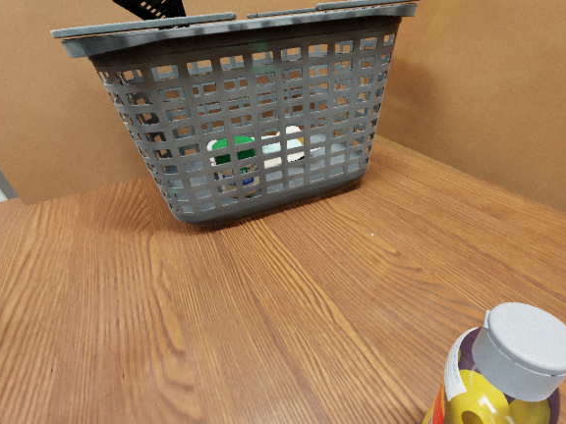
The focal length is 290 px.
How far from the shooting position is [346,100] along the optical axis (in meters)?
0.557

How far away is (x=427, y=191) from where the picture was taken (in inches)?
19.47

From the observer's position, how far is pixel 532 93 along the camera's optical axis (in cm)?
40.0

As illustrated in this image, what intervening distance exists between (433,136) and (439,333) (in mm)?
414

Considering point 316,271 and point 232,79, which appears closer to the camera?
point 316,271

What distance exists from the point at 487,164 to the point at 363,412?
1.501 feet

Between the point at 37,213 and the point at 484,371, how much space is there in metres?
0.710

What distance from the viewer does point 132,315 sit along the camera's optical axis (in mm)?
338

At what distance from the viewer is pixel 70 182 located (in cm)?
60.1

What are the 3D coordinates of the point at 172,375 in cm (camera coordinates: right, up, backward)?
(-10.5, -15.6, -27.6)

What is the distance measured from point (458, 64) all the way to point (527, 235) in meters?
0.293

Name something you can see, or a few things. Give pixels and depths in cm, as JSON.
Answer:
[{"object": "grey plastic basket", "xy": [195, 184], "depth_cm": 54.0}]

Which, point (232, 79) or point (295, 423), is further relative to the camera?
point (232, 79)

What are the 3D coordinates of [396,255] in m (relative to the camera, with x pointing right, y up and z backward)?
(0.150, -0.058, -0.376)

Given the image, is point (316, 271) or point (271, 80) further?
point (271, 80)

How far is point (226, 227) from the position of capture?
1.524 ft

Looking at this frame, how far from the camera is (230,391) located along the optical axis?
0.259m

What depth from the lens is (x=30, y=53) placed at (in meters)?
0.492
